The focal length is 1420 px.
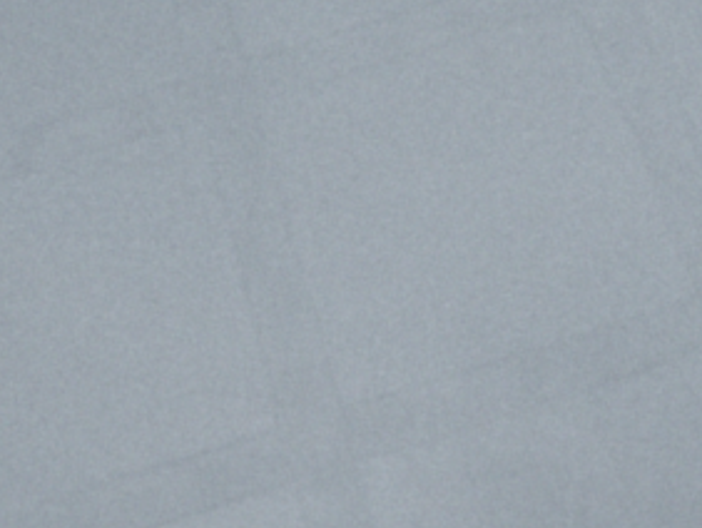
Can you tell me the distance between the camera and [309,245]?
11.77 inches

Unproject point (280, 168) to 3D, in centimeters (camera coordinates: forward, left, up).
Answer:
(31.0, 1.5, 2.1)

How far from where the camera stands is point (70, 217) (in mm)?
313

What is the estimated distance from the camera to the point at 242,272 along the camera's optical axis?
29.8 cm

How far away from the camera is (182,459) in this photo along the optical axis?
280 millimetres

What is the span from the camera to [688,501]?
0.26 meters

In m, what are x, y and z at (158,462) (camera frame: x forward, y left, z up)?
(0.280, 0.037, -0.039)

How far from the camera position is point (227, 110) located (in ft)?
1.05

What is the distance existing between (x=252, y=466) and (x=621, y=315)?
0.08 m

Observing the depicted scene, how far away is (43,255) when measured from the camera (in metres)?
0.31

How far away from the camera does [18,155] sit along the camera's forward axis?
0.32 metres

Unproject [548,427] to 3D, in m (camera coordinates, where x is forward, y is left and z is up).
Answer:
(0.269, -0.038, -0.031)

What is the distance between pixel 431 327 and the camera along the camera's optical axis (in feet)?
0.93
